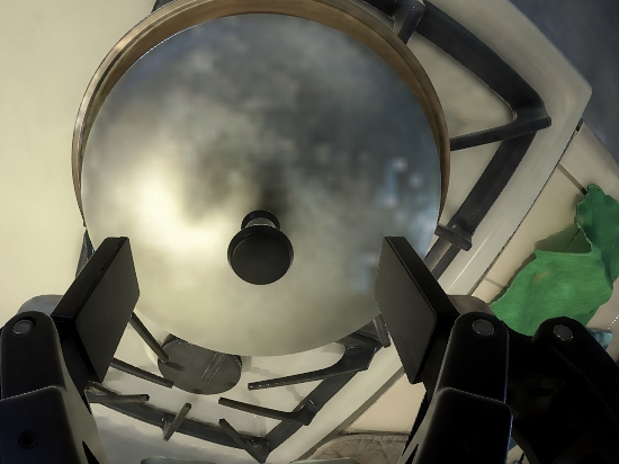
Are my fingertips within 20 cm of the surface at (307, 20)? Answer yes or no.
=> Yes.
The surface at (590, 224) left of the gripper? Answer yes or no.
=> No.
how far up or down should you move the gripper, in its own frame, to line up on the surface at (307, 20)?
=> The gripper's vertical error to the surface at (307, 20), expressed in its own frame, is 7.0 cm up.
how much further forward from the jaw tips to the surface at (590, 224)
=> The surface at (590, 224) is 9.9 cm ahead.
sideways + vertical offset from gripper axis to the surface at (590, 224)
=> The gripper should go 28.1 cm to the right and 4.6 cm down.
